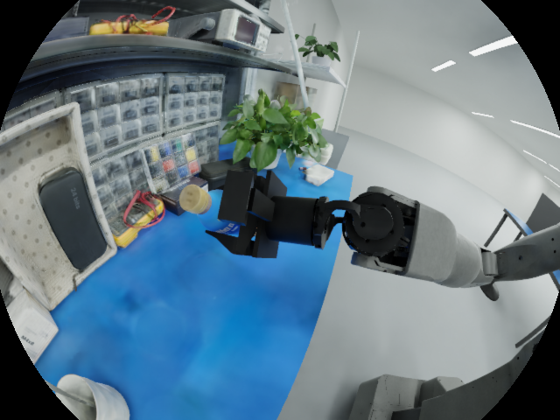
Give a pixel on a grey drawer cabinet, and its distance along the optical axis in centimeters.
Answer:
(197, 95), 53.8 centimeters

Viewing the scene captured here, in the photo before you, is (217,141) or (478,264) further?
(217,141)

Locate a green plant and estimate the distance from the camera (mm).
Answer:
[254, 133], 719 mm

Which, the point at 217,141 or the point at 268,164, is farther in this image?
the point at 217,141

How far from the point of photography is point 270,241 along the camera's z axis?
24.8 centimetres

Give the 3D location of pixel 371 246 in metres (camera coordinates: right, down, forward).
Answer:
(0.089, 0.036, 0.180)

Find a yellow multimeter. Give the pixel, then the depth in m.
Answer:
[122,228], 0.372 m

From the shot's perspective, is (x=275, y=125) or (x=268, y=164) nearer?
(x=268, y=164)

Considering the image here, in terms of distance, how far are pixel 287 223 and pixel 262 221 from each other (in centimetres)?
2.7

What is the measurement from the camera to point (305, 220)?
0.689ft

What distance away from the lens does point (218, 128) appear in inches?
28.10

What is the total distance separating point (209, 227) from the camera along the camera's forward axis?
24.9 centimetres

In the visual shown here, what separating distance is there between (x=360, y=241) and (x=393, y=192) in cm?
7.4

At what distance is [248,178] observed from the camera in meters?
0.16

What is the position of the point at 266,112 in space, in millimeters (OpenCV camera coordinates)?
(-47, -336, 633)

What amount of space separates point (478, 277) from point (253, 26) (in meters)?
0.80

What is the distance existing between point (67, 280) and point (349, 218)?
21.80 inches

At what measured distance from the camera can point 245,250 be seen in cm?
22.3

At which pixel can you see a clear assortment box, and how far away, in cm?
(173, 160), 50.9 cm

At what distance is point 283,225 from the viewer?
8.63 inches

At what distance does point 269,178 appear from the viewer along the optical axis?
0.23m
